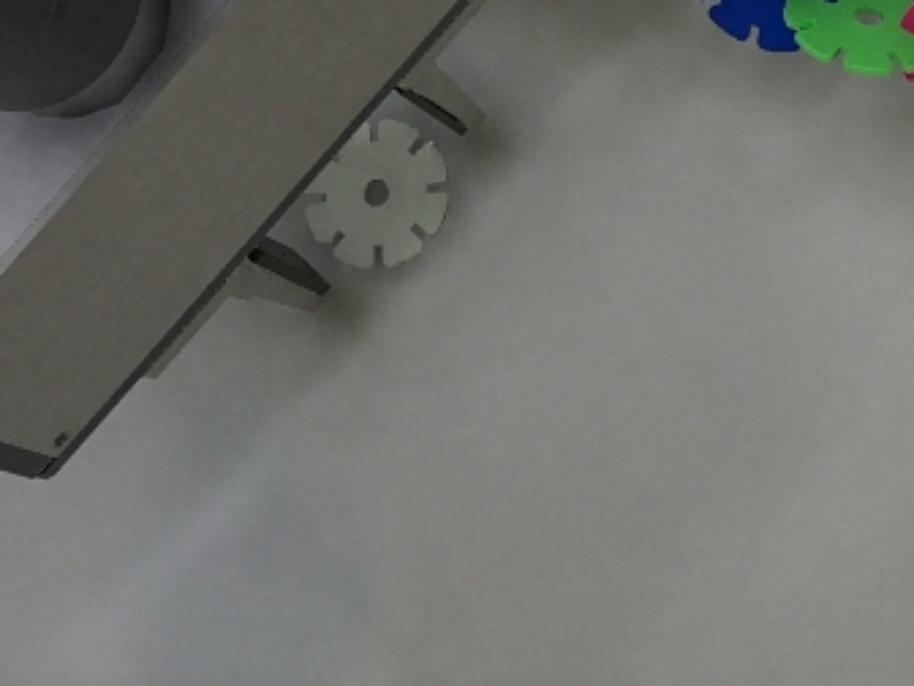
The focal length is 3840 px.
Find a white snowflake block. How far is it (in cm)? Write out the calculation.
Position in the image: (327, 221)
Edge pixels: (334, 252), (432, 142)
Size in pixels = sqrt((432 - 334)^2 + (252 - 142)^2) = 147 px
True size ≈ 3.2 cm
Distance from the camera = focal length * true size / size in pixels = 3840 * 3.2 / 147 = 83.6 cm
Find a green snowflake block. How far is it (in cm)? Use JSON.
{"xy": [885, 1], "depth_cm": 74.9}
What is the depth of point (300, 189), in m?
0.73
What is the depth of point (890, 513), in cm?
78.5
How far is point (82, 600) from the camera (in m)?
0.83
